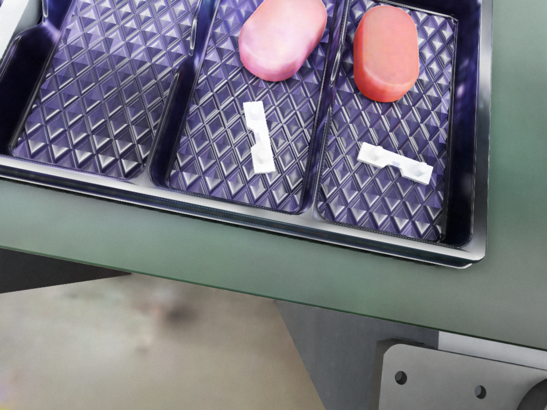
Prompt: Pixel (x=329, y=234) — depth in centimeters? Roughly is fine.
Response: That's 12 centimetres.

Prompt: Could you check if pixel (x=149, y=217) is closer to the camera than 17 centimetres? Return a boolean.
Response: true

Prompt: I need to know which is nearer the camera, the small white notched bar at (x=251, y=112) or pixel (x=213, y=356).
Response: That would be the small white notched bar at (x=251, y=112).

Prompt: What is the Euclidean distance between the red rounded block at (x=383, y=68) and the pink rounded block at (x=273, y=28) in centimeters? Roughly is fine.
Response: Roughly 6 centimetres in a straight line.

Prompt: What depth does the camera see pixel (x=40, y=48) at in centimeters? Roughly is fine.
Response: It's 14 centimetres away.

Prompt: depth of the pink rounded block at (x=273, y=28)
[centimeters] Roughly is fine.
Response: About 14 centimetres.

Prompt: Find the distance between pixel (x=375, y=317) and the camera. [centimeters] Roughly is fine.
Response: 13 centimetres, roughly.

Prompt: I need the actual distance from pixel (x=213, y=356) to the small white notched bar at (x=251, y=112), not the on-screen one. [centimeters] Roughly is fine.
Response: Approximately 89 centimetres.

